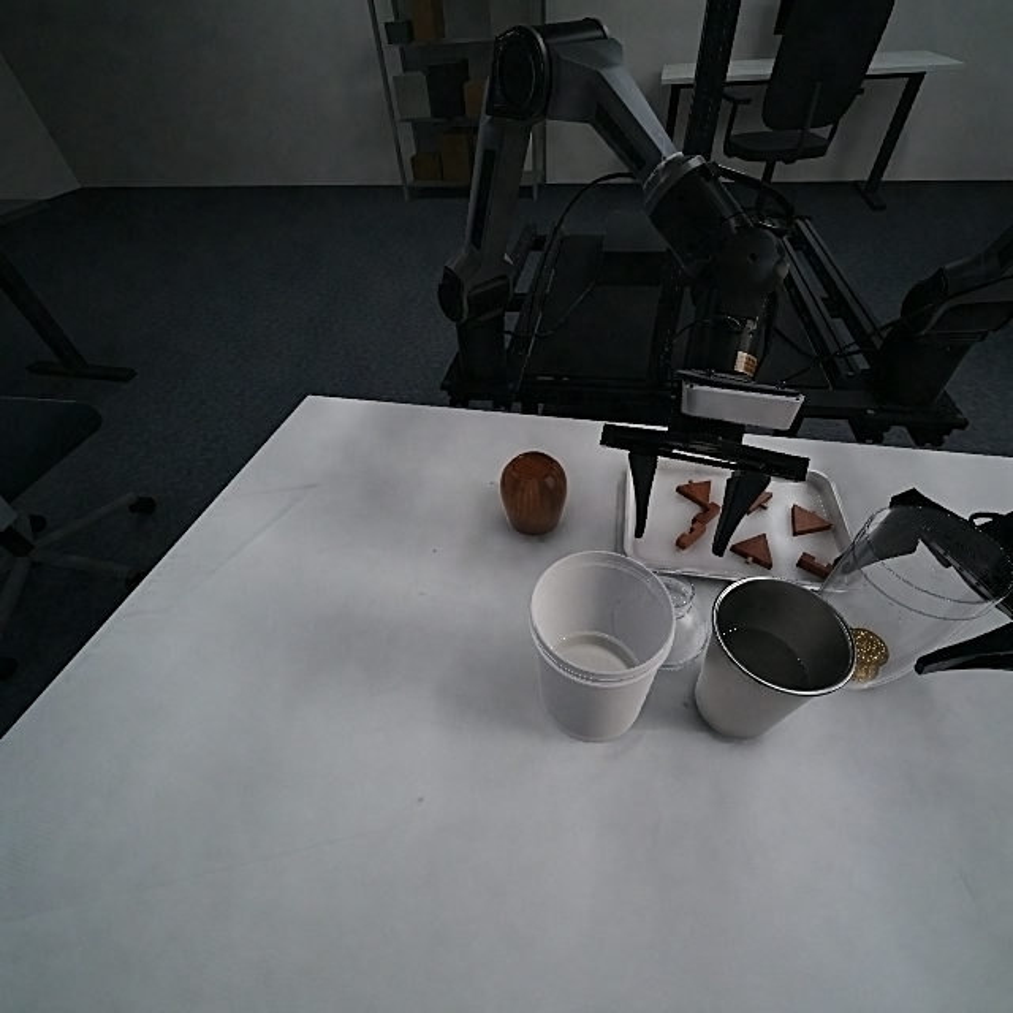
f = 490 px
<question>how wide the translucent plastic container @ (x=608, y=651) is? [millimeters]</question>
<answer>88 mm</answer>
<question>What would you say the width of the brown wooden cup @ (x=527, y=485) is? [millimeters]</question>
<answer>72 mm</answer>
<question>Actual length of the silver metal cup @ (x=787, y=648), please. [millimeters]</question>
<answer>130 mm</answer>
